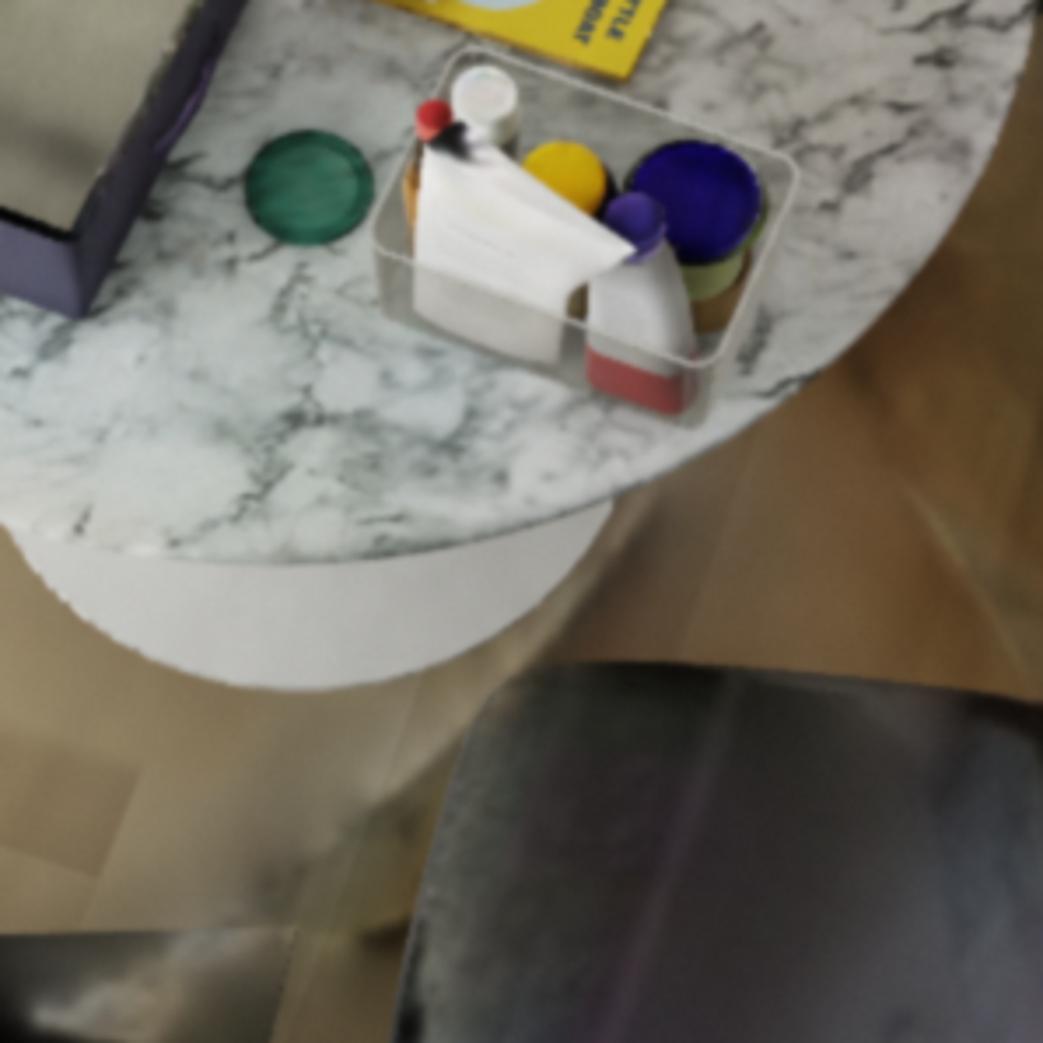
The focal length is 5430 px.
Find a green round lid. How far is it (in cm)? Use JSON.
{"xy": [292, 204], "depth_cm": 362.6}
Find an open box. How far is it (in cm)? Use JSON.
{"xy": [71, 57], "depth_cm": 369.8}
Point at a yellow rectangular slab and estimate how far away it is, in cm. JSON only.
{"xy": [561, 12], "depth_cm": 369.0}
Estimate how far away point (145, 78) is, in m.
3.686
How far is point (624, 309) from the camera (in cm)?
344.1
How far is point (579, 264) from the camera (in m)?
3.386
